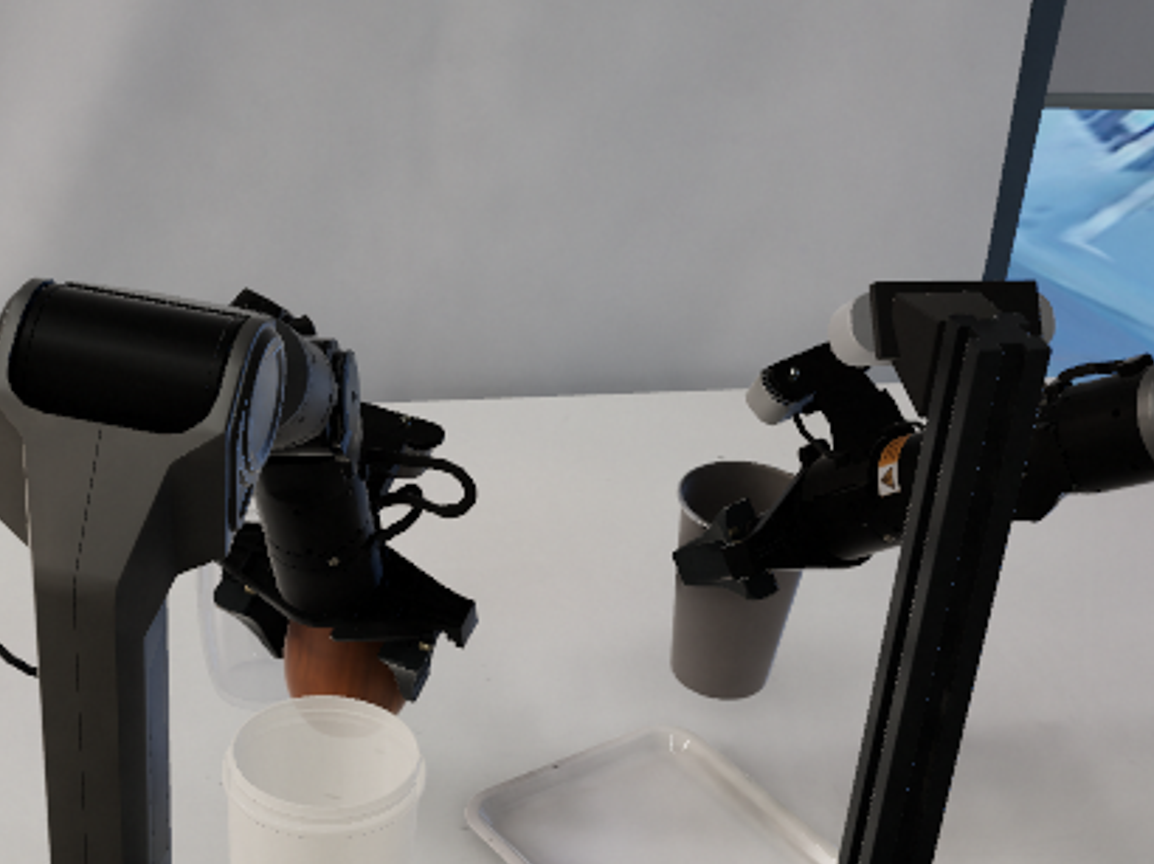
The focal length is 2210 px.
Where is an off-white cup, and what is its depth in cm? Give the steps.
Position in the image: (350, 834)
Endpoints: (230, 855), (413, 855)
Size in the image = 413 − 230 = 183 px
Real size ≈ 9.3 cm
Depth = focal length × real size / size in the image = 2210 × 9.3 / 183 = 112.3 cm
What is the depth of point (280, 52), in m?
1.614
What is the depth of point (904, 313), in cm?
84.0
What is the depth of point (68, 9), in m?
1.545
